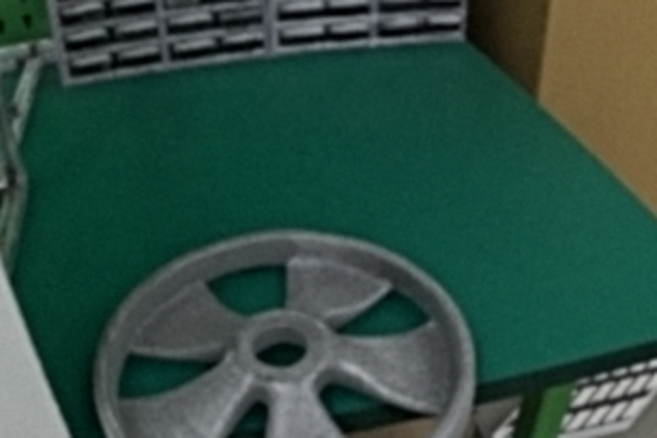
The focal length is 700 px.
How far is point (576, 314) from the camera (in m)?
0.605
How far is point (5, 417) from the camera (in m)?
0.442
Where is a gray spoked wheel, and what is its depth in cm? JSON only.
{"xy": [323, 290], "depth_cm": 61.1}
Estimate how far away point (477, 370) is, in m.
0.555
